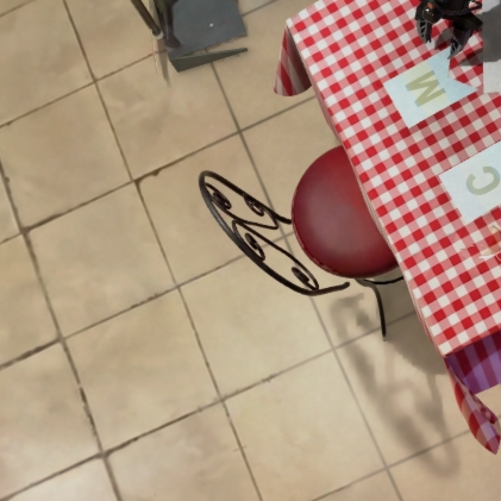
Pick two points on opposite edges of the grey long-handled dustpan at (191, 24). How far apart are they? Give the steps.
Physical span ~ 25.4 cm
Opposite edges: (151, 37), (238, 10)
Span in the image = sqrt((238 - 151)**2 + (37 - 10)**2) = 91 px
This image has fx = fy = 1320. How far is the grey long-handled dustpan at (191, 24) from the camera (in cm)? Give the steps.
Depth = focal length * physical span / span in the image = 1320 * 25.4 / 91 = 368.4 cm
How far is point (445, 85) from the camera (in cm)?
259.0
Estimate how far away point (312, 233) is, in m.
2.862
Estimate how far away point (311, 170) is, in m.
2.903
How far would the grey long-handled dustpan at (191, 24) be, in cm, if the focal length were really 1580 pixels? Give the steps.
Depth = focal length * physical span / span in the image = 1580 * 25.4 / 91 = 441.0 cm
